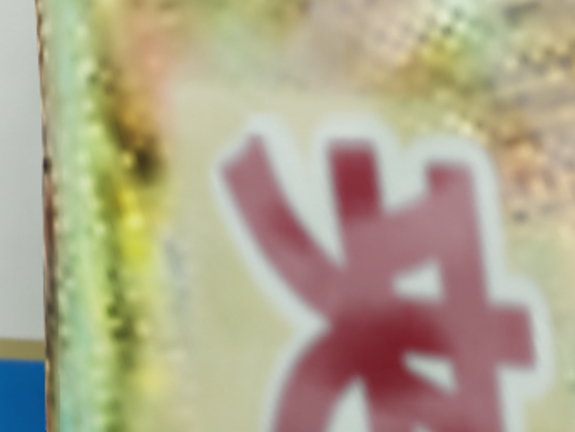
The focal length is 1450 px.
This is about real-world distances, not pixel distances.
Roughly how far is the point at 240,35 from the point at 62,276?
0.026 meters

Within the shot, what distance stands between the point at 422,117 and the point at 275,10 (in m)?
0.014

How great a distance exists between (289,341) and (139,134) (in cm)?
2.1

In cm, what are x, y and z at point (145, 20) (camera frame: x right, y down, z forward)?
(-1.1, -1.5, 11.6)

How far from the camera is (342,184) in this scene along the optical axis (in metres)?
0.117

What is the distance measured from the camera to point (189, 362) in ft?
0.399

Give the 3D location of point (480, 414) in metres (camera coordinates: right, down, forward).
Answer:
(0.016, 0.017, 0.121)

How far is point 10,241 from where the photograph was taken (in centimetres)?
18.4

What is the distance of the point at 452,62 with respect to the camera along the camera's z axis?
11.6 centimetres

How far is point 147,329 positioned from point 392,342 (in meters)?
0.020

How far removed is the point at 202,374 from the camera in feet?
0.400

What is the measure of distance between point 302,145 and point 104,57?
0.057 feet

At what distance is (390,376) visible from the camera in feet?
0.396

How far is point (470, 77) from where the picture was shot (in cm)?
11.6

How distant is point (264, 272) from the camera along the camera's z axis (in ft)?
0.391

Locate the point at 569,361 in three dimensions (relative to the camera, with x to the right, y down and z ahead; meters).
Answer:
(0.023, 0.012, 0.119)

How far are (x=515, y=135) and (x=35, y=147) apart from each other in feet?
0.270

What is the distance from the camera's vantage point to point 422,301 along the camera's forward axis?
0.390ft
